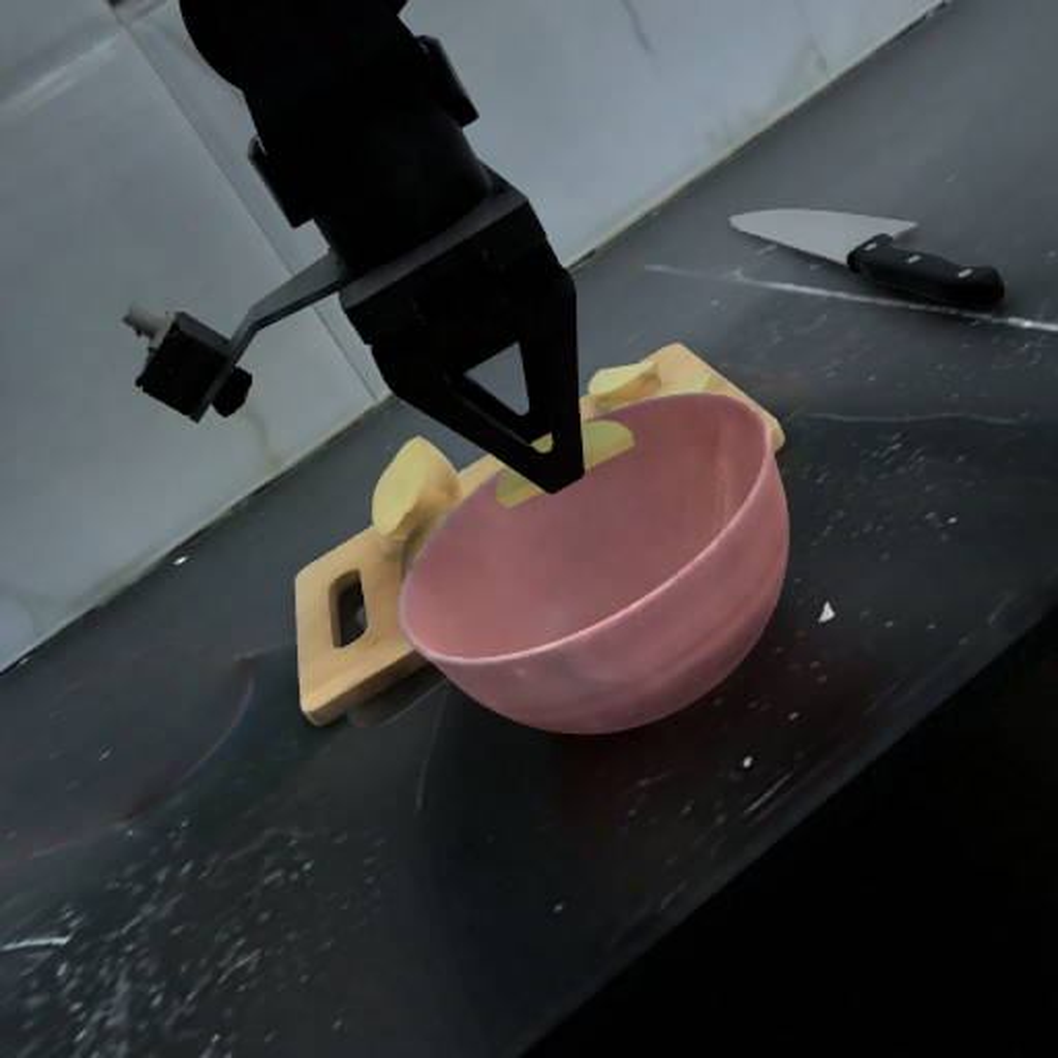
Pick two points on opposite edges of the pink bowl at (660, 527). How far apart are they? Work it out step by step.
True size ≈ 12.8 cm
Opposite edges: (444, 673), (780, 479)
Size in the image = sqrt((780 - 444)^2 + (673 - 479)^2) = 388 px
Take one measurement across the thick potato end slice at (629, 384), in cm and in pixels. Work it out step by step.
True size ≈ 3.9 cm
Opposite edges: (591, 394), (660, 376)
Size in the image = sqrt((660 - 591)^2 + (394 - 376)^2) = 71 px
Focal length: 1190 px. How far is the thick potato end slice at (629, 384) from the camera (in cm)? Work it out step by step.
Depth = focal length * true size / size in the image = 1190 * 3.9 / 71 = 65.4 cm
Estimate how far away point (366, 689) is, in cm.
55.0
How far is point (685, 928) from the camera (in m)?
0.36
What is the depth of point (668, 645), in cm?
37.5
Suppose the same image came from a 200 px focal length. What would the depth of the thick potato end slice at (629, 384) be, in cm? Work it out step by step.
Depth = focal length * true size / size in the image = 200 * 3.9 / 71 = 11.0 cm
